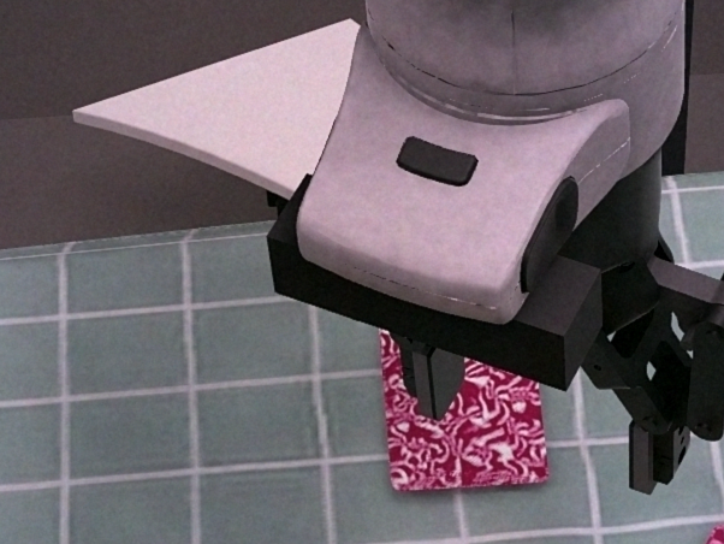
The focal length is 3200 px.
Query: Looking at this photo, what's the depth of the surface at <309, 415> in millimetres? Don't use digits.
Result: one thousand one hundred sixty-eight millimetres
Query: Find which of the surface at <396, 515> and the surface at <625, 61> lies farther from the camera.
Result: the surface at <396, 515>
Query: camera to the surface at <556, 537> distance pls
In millimetres, please. Don't use digits.
Result: one thousand one hundred thirty-two millimetres
Query: Would the surface at <587, 437> be more than 500 millimetres from the camera in this shot?
Result: yep
Query: Estimate depth: the surface at <476, 443>. In millimetres, please. Don't use digits.
Result: one thousand one hundred fifty-five millimetres
Query: Say the depth of the surface at <309, 419>. In millimetres, please. Don't use digits.
Result: one thousand one hundred sixty-seven millimetres
Query: In three-dimensional space, how far apart are the surface at <587, 437> and the surface at <556, 537> in millimetres? Don't use digits.
Result: forty-four millimetres
